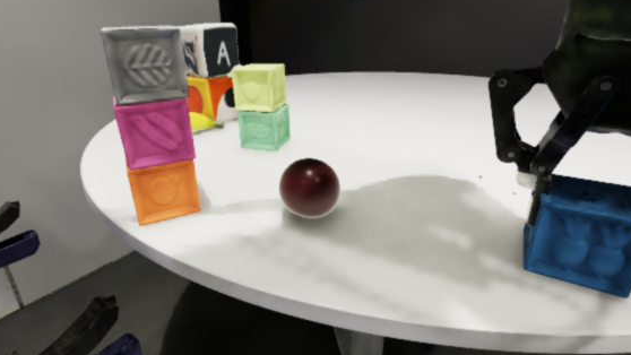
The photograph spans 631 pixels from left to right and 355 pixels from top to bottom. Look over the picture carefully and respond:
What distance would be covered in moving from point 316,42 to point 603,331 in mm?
1390

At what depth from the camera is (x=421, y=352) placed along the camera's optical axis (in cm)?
106.1

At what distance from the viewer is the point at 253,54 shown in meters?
1.667

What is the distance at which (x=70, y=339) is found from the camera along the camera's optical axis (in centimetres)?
22.3

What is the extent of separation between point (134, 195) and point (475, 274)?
267 mm

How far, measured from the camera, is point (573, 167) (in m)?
0.418

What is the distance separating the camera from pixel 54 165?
3.647ft

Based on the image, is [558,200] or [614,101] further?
[558,200]

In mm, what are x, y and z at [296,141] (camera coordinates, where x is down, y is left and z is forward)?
(-52, 29, 500)

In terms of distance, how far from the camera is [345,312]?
0.219 m

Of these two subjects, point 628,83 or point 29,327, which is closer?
point 628,83

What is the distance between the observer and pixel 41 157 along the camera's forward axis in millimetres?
1073

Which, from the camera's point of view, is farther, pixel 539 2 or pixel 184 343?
pixel 184 343

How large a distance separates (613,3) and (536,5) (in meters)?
0.989

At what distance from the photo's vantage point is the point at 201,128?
21.23 inches

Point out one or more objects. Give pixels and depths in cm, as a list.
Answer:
- pink cube [157,133]: 27.4 cm
- light green cube [265,80]: 42.7 cm
- orange cube [167,193]: 29.9 cm
- plum [304,176]: 28.9 cm
- blue cube [573,223]: 22.8 cm
- grey cube [147,62]: 25.0 cm

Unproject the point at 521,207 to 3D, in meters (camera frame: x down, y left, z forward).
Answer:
(0.026, -0.187, 0.335)

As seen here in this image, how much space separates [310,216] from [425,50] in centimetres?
106.1
